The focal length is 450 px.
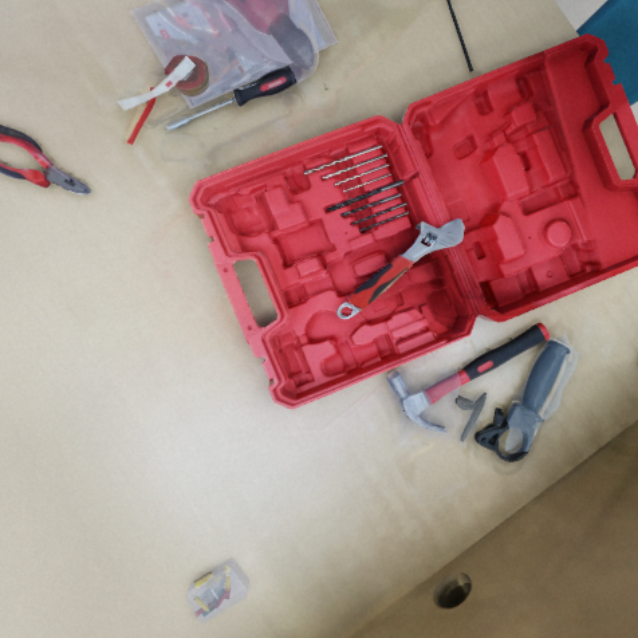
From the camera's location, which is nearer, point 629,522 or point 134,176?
point 629,522

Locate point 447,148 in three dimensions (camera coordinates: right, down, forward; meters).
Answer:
(0.170, -0.230, 0.608)

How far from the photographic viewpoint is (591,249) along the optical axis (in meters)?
0.606

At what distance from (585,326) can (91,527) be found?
2.355 feet

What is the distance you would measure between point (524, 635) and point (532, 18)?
756 mm

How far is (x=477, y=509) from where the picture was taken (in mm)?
636

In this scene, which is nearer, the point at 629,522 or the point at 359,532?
the point at 629,522

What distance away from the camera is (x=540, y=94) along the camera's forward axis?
60.1 centimetres

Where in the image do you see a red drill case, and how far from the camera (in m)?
(543, 126), 0.596 m

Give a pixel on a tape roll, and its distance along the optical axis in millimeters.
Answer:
(181, 63), 558 millimeters

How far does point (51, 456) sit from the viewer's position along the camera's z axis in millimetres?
591

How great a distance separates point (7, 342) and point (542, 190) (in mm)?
730

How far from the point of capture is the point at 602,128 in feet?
2.093

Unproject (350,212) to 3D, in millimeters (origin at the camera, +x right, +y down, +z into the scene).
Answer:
(40, -140, 591)

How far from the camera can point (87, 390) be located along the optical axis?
0.593 m

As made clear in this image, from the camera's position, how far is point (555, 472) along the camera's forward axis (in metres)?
0.643

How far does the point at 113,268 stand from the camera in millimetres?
592

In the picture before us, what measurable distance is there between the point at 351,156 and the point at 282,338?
0.837ft

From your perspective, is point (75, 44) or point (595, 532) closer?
point (595, 532)
